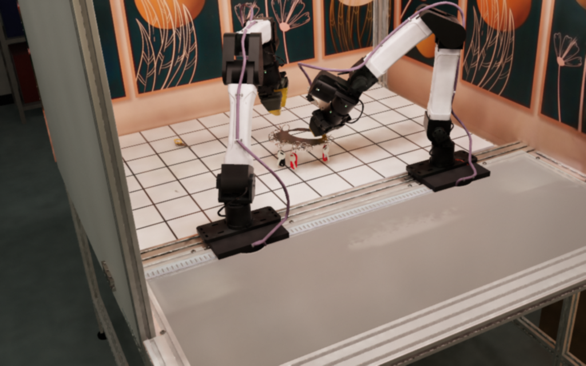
[request] How far away from the viewer does the spot at pixel column 217, row 185 sit?
[reply] 1.58 meters
[request] Find the distance between the spot at pixel column 235, row 176 and the camera.
[reply] 1.56 meters
[request] What depth would a depth sensor at the camera report for the metal key plate at pixel column 293, row 139?
[reply] 1.89 meters
[request] How far back from the lens is the spot at pixel column 113, row 46?
[reply] 2.11 meters
